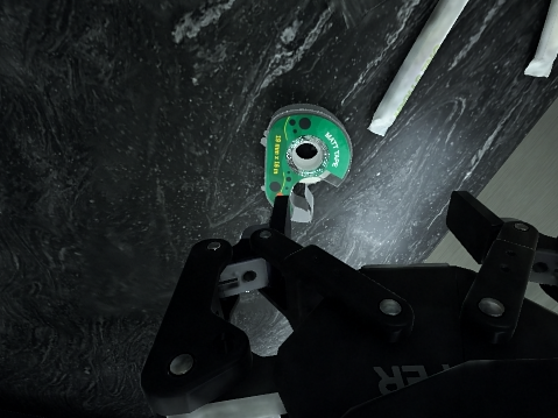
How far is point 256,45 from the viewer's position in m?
0.22

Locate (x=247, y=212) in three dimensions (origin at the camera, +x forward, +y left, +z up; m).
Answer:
(0.296, 0.028, -0.003)

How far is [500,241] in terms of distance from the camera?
0.09m

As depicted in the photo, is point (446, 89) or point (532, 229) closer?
point (532, 229)

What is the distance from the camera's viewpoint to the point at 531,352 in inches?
2.43

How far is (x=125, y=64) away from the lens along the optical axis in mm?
240

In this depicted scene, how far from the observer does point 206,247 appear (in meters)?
0.11

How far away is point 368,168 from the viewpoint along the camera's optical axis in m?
0.26

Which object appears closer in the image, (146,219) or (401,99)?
(401,99)

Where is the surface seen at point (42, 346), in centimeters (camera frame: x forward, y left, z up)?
(41.8, 29.7, -17.6)

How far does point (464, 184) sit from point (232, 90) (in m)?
0.22

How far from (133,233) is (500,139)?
35.8 cm

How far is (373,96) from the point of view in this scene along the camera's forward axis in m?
0.23

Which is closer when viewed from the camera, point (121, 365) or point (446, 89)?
point (446, 89)

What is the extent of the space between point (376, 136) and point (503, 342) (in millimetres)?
209

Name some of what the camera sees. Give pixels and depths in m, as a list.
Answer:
- white wrapped straw [409,70]: 0.207 m
- green tape [323,136]: 0.228 m

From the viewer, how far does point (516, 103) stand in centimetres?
22.3

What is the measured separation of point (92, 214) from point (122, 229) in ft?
0.10
